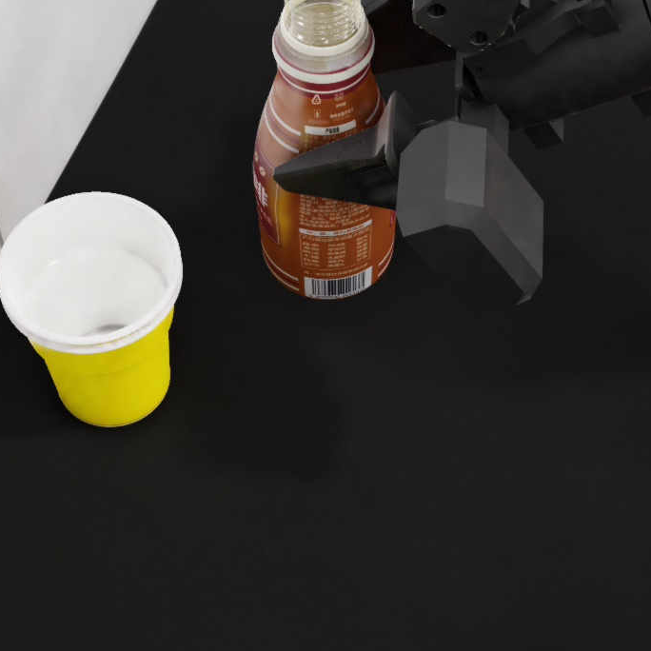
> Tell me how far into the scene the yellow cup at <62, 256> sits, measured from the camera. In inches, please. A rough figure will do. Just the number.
27
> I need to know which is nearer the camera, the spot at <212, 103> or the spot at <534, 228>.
spot at <534, 228>
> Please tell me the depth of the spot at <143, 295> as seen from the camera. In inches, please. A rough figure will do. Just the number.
28
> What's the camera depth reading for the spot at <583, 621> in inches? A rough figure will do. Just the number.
26
